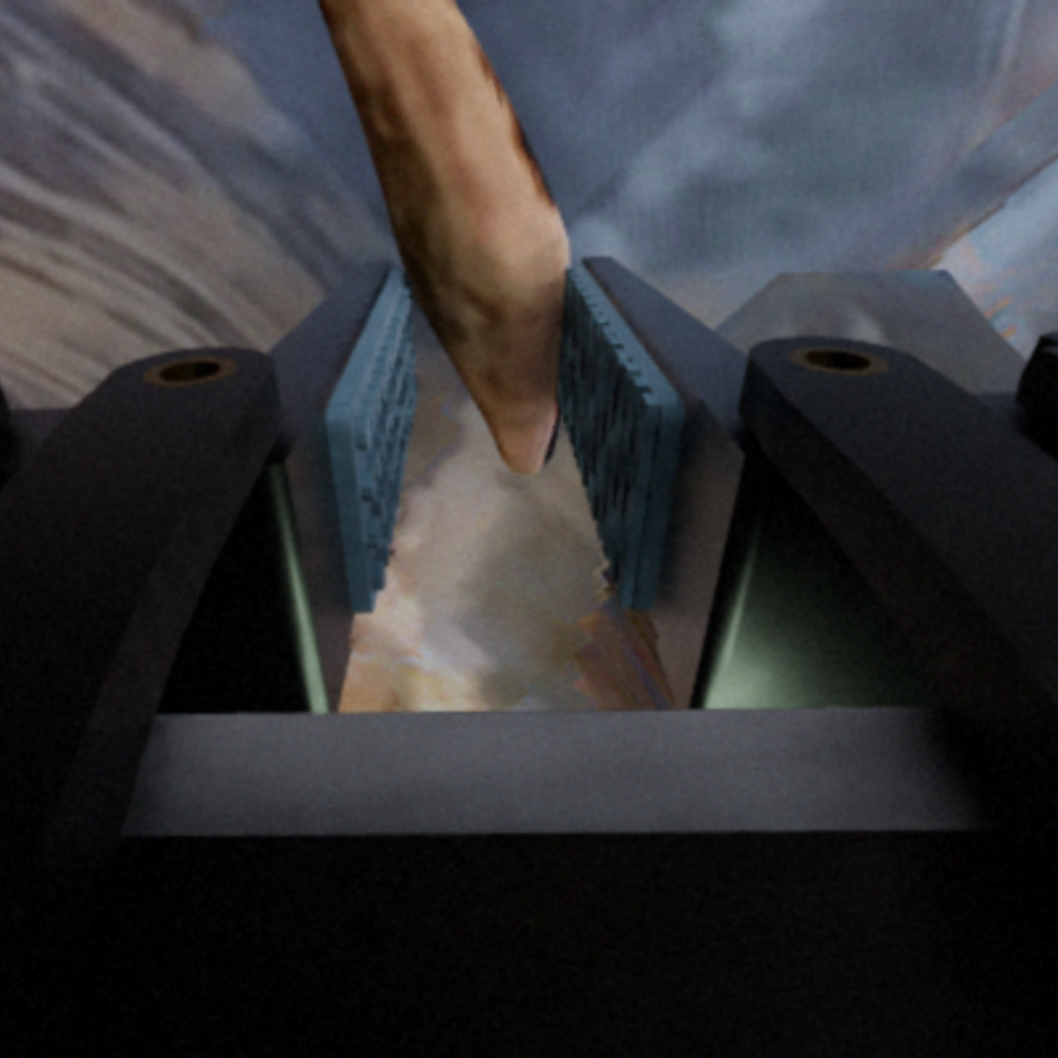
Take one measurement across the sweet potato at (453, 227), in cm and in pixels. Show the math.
Physical size ≈ 2.4 cm
Edge pixels: (397, 246), (552, 194)
Size in pixels = sqrt((552 - 397)^2 + (246 - 194)^2) = 163 px
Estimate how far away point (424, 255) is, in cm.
9.7
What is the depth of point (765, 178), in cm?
12.5
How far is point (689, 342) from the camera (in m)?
0.07
